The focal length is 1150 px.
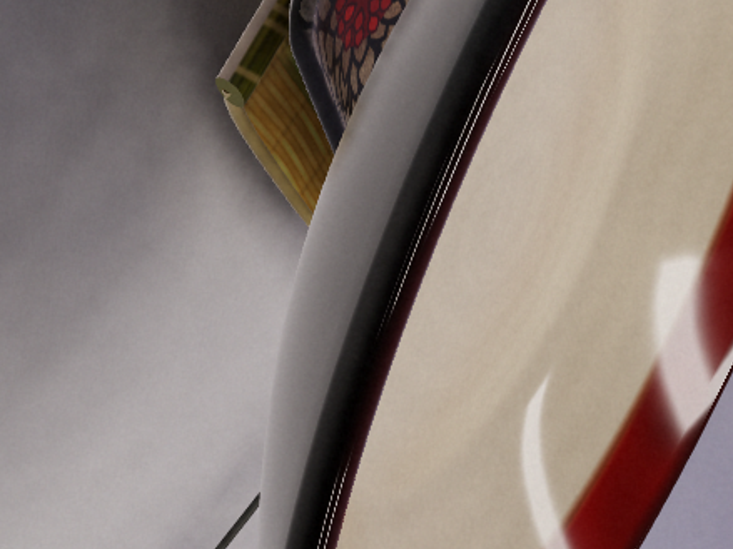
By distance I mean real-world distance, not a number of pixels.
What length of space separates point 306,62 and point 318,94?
0.014 m

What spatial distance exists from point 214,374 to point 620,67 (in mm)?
233

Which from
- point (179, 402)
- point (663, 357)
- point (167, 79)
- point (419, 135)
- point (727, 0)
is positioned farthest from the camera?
point (179, 402)

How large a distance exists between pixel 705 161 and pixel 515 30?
0.171 meters

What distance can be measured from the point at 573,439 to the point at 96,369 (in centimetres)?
16.2

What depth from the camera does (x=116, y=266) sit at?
1.109 feet

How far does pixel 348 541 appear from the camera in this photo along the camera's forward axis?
186mm

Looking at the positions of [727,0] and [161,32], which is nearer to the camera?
[727,0]

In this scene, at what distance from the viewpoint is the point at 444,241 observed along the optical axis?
0.178 m

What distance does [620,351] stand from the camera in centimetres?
25.9

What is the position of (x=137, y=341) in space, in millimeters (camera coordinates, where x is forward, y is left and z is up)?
(363, 72, -21)

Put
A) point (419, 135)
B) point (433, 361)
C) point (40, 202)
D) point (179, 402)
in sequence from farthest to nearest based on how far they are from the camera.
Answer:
point (179, 402)
point (40, 202)
point (433, 361)
point (419, 135)

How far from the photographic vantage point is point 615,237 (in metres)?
0.250

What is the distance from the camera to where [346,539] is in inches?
7.28

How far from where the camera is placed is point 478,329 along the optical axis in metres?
0.207

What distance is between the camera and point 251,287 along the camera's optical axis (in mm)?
407

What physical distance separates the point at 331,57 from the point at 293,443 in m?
0.218

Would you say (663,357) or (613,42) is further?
(663,357)

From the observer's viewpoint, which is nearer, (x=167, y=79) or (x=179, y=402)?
(x=167, y=79)

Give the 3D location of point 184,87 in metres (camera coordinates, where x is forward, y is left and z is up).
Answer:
(0.329, 0.052, 0.053)

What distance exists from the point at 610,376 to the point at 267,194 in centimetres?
16.6

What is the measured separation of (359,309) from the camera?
96mm

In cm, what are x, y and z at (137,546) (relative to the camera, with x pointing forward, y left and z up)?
(41.9, 8.4, -9.9)
